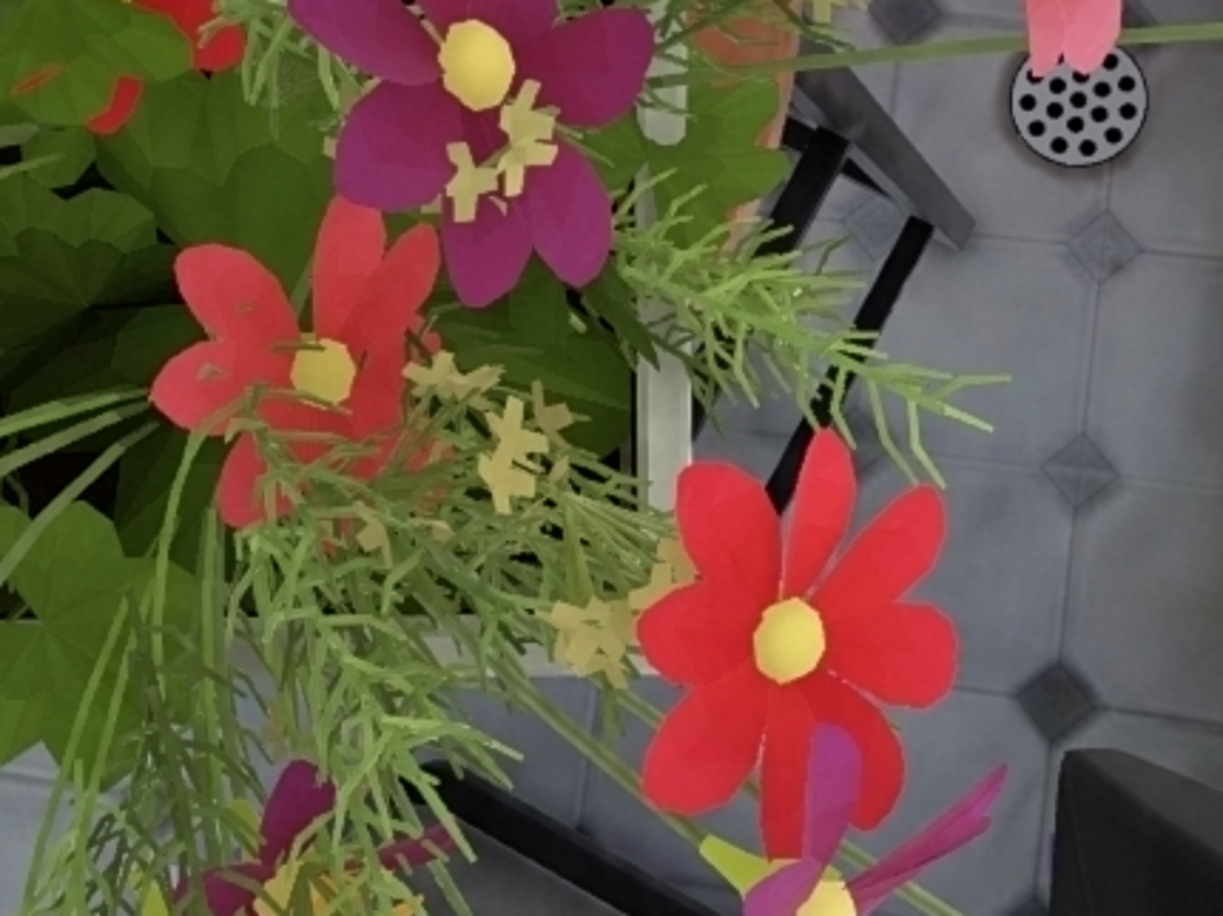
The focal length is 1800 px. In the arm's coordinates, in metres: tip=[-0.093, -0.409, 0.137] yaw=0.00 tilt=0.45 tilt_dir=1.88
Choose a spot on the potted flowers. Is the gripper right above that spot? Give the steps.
Potted flowers: at (322, 180)
Where the gripper would land: (688, 745)
Error right in the picture ~ -0.059 m
Error up in the picture ~ 0.062 m
Picture right, in the arm's axes = (cos(yaw), sin(yaw)) = (cos(0.00), sin(0.00)) = (1.000, 0.000)
Picture up, in the arm's axes = (-sin(yaw), cos(yaw)) = (0.000, 1.000)
Move = error right * picture right + error up * picture up = -0.059 * (1.000, 0.000) + 0.062 * (0.000, 1.000) = (-0.059, 0.062) m
New position = tip + move = (-0.093, -0.409) + (-0.059, 0.062) = (-0.152, -0.347) m
Distance to move = sqrt((-0.059)**2 + 0.062**2) = 0.086 m
Lined up (within 0.02 m)? 0.086 >= 0.02, so no
